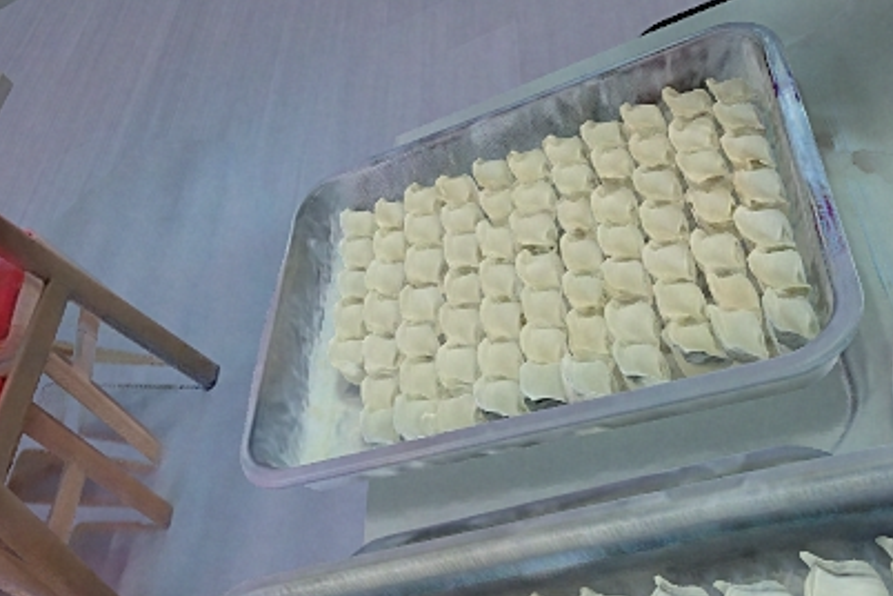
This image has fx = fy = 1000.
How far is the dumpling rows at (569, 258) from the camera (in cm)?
66.9
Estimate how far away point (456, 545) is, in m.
0.473
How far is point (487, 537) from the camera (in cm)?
46.7
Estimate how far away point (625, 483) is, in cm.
50.2
